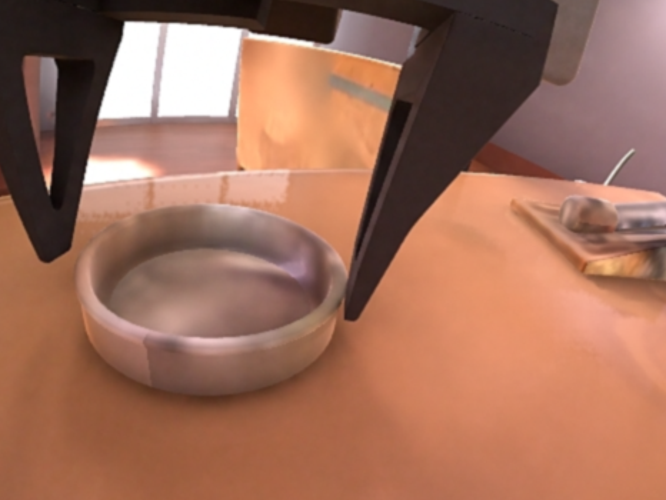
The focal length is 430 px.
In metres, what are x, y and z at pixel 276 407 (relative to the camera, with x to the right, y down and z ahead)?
(-0.014, 0.038, 0.100)

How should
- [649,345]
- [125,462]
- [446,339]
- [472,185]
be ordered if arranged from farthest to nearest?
[472,185], [649,345], [446,339], [125,462]

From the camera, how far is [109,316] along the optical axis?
0.092 m

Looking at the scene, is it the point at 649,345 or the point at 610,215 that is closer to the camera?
the point at 649,345

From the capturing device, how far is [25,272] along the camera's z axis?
128mm

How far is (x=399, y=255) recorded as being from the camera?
0.188 meters

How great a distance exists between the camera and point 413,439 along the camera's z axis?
0.097 meters

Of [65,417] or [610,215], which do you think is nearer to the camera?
[65,417]

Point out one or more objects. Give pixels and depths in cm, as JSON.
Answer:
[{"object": "round metal container", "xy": [139, 295], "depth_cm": 12.5}, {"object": "small plastic packet", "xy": [576, 232], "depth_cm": 24.3}]

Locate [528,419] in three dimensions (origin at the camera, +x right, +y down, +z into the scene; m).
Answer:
(0.056, 0.048, 0.108)

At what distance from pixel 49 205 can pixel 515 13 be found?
0.123 meters

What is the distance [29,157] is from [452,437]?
0.132 meters

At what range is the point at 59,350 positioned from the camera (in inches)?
3.97

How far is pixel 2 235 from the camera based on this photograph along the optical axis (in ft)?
0.478

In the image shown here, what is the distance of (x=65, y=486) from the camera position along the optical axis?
6.8 centimetres

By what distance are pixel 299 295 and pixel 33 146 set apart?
94 millimetres

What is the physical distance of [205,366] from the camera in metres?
0.093

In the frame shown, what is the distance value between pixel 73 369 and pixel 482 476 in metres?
0.107
